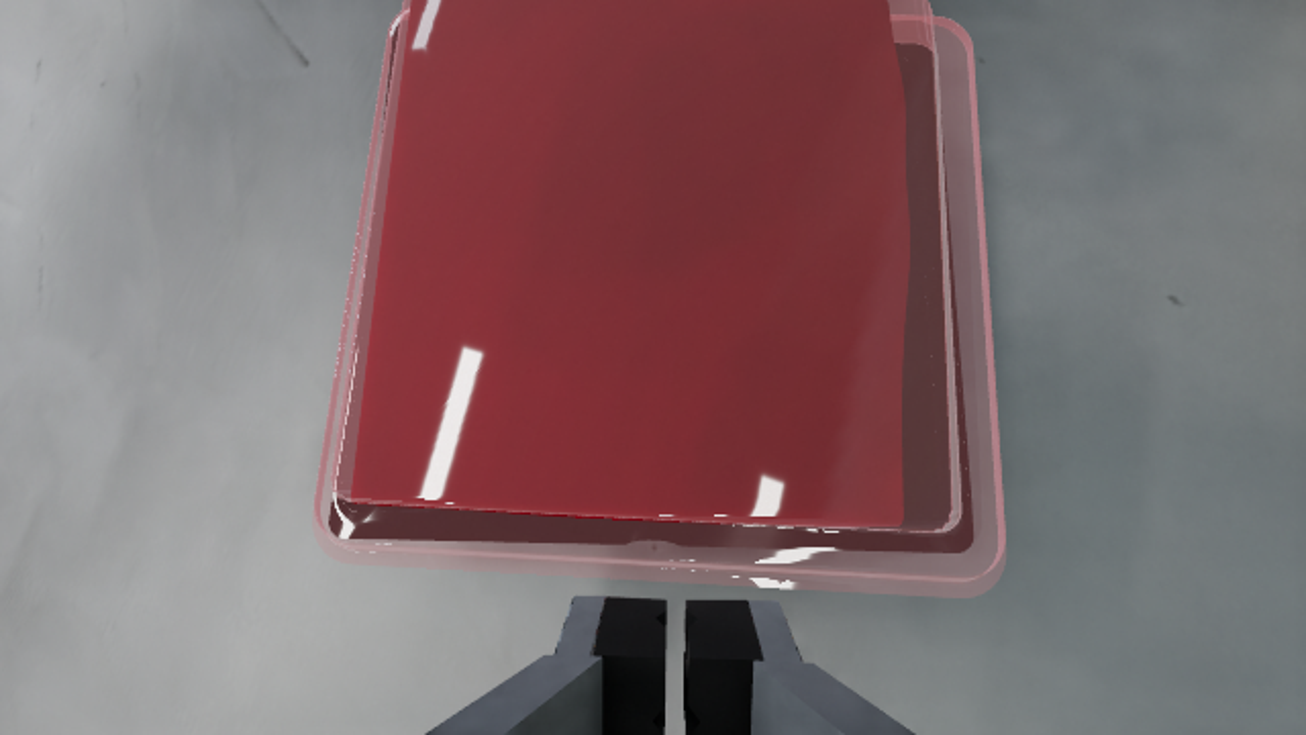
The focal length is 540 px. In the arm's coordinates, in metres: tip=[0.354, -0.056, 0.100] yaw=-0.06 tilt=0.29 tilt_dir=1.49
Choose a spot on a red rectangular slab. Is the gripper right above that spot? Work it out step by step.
Red rectangular slab: at (584, 364)
Spot straight below the gripper: (670, 579)
Gap right in the image: about -0.020 m
Gap up in the image: about 0.048 m
Image right, in the arm's axes = (cos(yaw), sin(yaw)) = (cos(-0.06), sin(-0.06)) = (0.998, -0.060)
Image up, in the arm's axes = (-sin(yaw), cos(yaw)) = (0.060, 0.998)
Move = gap right * image right + gap up * image up = -0.020 * (0.998, -0.060) + 0.048 * (0.060, 0.998) = (-0.017, 0.049) m
Goal = tip + move = (0.354, -0.056) + (-0.017, 0.049) = (0.337, -0.007) m
Length of the move = sqrt((-0.017)^2 + 0.049^2) = 0.052 m
Lined up (within 0.02 m)? 0.052 >= 0.02, so no
